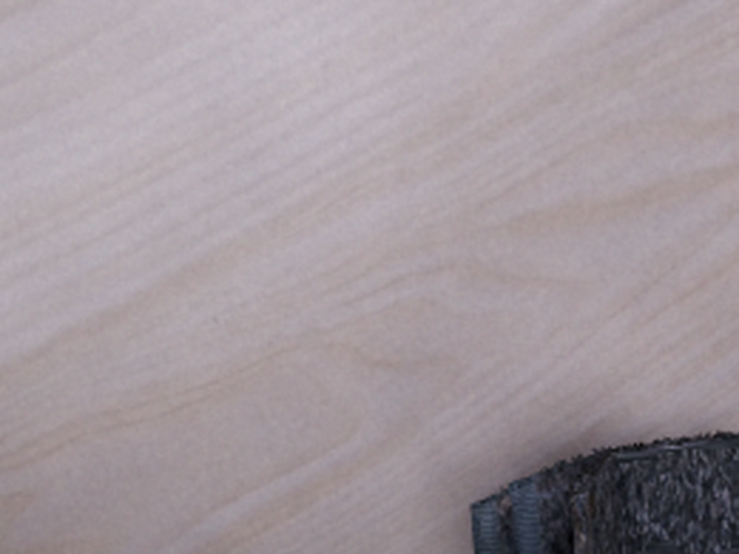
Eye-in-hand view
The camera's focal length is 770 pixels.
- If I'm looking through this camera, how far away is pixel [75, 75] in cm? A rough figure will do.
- Depth: 23 centimetres.
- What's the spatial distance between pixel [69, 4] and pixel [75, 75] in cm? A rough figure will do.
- Best guess: 2 centimetres.
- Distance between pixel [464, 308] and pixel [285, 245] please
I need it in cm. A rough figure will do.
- 5 centimetres
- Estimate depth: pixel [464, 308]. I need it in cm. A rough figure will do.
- Its depth is about 20 centimetres.
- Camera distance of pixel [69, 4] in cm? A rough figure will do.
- I'd say 23 centimetres.
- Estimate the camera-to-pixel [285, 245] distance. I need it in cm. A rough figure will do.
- Its depth is about 21 centimetres.
